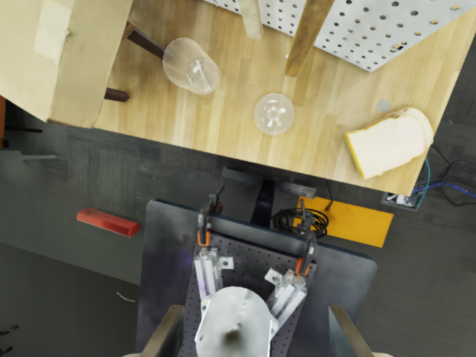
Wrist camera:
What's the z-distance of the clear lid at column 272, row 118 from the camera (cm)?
38.6
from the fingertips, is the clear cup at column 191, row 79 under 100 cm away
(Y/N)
Y
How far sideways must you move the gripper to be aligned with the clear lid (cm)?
3.9 to the right
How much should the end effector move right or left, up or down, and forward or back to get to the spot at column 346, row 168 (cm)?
21.8 to the right, 10.8 up, 28.9 forward
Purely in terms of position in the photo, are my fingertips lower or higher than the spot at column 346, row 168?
lower
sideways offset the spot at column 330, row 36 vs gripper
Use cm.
14.0 to the right
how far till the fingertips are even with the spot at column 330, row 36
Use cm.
17.5
